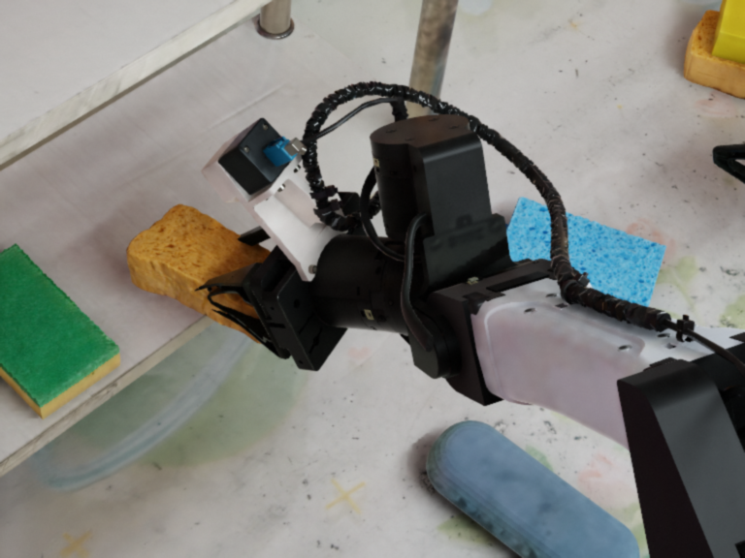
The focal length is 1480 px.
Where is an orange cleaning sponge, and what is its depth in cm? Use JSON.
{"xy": [207, 248], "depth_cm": 96.4}
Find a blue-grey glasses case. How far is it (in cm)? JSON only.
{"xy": [469, 454], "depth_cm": 100.9}
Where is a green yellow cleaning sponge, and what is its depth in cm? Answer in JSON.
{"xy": [31, 362], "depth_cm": 96.2}
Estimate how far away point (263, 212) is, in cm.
87.4
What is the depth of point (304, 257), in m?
0.88
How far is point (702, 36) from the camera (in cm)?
127.8
